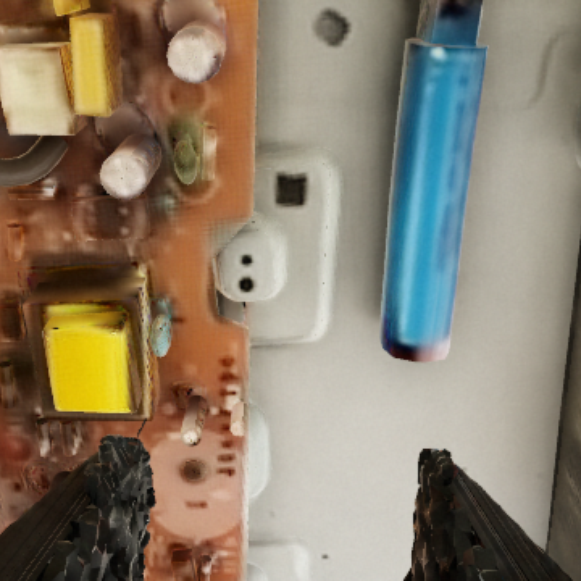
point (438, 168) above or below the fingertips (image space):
above
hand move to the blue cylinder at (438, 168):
right 1.2 inches; up 0.4 inches; forward 3.5 inches
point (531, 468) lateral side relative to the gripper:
right
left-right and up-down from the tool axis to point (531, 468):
right 2.8 inches; down 3.4 inches
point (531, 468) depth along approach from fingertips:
3.9 inches
